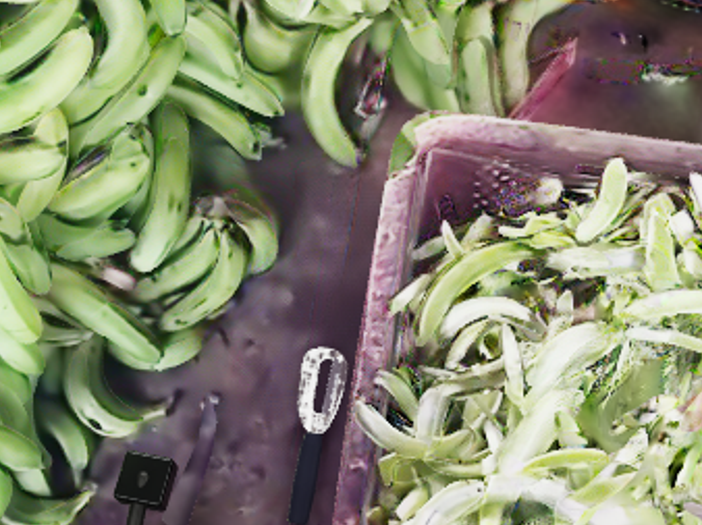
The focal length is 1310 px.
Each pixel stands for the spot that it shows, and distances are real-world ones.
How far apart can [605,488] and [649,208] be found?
0.204 m

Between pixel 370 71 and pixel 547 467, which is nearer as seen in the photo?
pixel 547 467

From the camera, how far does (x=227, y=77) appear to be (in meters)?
1.179

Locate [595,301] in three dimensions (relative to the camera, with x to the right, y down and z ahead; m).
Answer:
(0.174, 0.028, 0.934)

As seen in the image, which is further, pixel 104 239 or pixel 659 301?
pixel 104 239

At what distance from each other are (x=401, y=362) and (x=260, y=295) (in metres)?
0.320

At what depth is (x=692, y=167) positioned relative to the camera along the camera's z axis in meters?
0.939

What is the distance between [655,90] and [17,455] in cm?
65.0

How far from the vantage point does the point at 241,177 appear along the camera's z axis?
124.8 centimetres

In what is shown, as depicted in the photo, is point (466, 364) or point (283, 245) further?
point (283, 245)

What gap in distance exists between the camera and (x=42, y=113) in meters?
1.032

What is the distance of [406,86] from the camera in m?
1.258

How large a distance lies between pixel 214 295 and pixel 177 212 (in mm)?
87

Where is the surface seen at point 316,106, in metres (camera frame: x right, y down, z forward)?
(-0.032, -0.145, 1.230)

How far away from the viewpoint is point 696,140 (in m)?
1.206

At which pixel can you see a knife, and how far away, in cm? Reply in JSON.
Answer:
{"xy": [192, 480], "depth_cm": 118.5}

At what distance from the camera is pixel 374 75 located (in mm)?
1257

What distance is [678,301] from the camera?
901 mm
